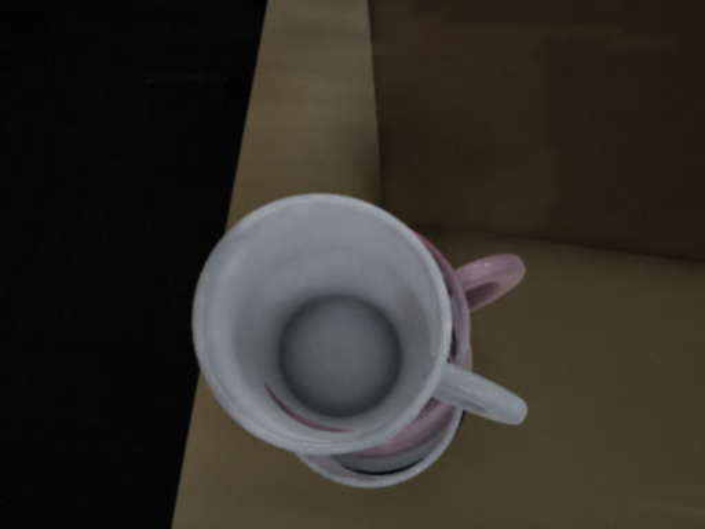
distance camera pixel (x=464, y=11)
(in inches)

Roughly 11.0 inches

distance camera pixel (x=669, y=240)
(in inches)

Roughly 17.5 inches

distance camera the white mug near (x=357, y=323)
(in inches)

Roughly 10.5 inches

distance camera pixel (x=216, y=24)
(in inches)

Roughly 59.5 inches

